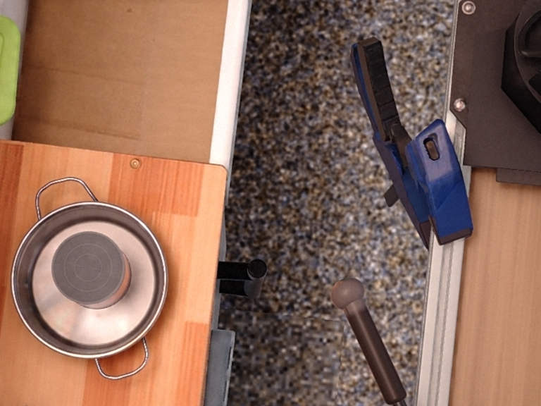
The silver metal pot at 110,335 lies at a distance from the can at 77,271 of about 7.3 centimetres.
The distance between the lens and pixel 497,228 is 99.1 centimetres.
The range from the camera to the silver metal pot at 110,335 is 97.5 centimetres.
The camera sees the can at 77,271 at a depth of 91.8 centimetres.
Seen from the camera, pixel 19,216 lies at a depth of 98.5 centimetres.
From the viewpoint of this photo, pixel 490,161 is 97.1 centimetres away.
In this image, the depth of pixel 186,218 is roughly 98.8 centimetres.
